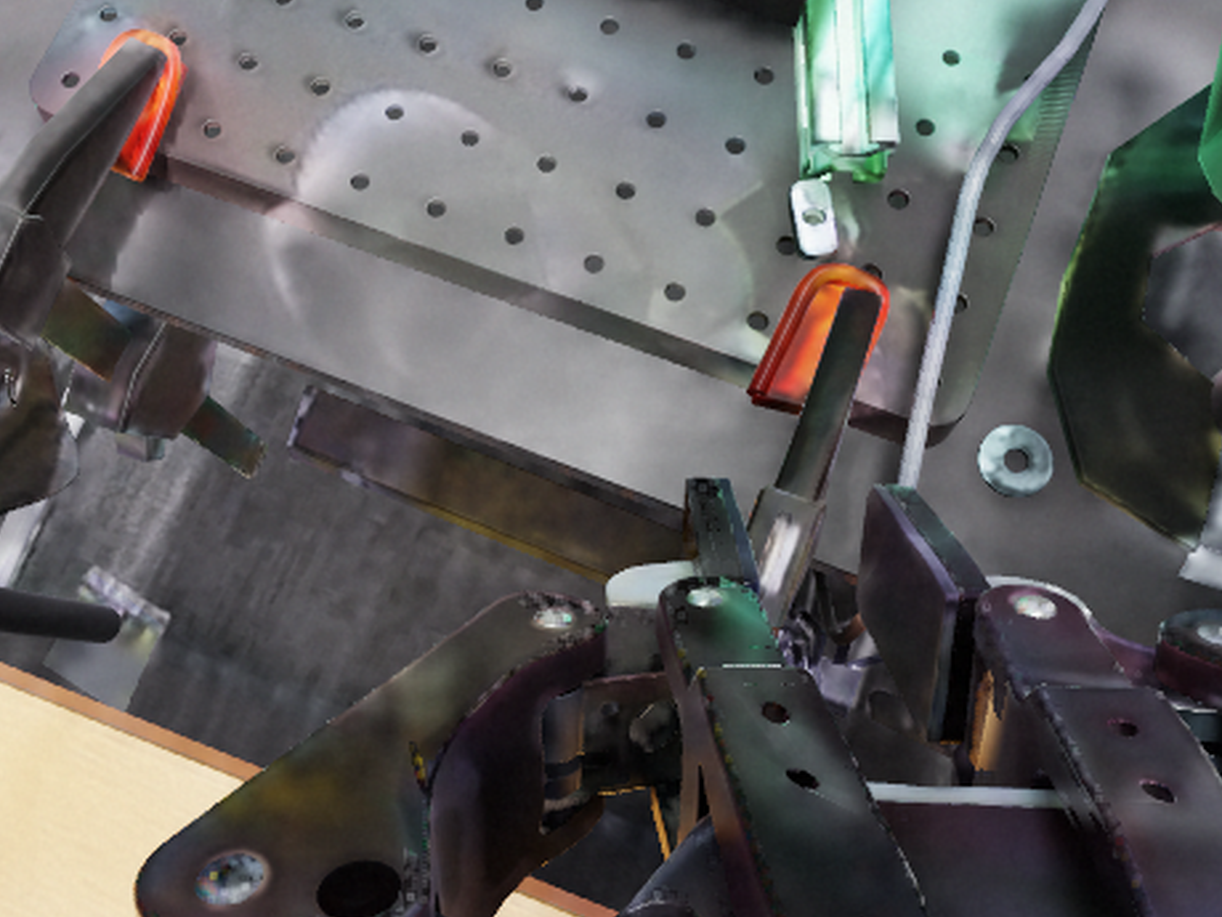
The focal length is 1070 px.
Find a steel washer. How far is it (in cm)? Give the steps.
Location: (986, 455)
Endpoints: (978, 461), (1051, 461)
Size in the image = 1051 - 978 = 73 px
Physical size ≈ 2.1 cm
Distance from the camera = focal length * physical size / size in the image = 1070 * 2.1 / 73 = 30.8 cm
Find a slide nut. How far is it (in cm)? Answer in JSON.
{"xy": [814, 245], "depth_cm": 31.0}
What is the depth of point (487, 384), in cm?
32.4
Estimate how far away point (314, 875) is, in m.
0.081
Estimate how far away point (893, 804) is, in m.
0.093
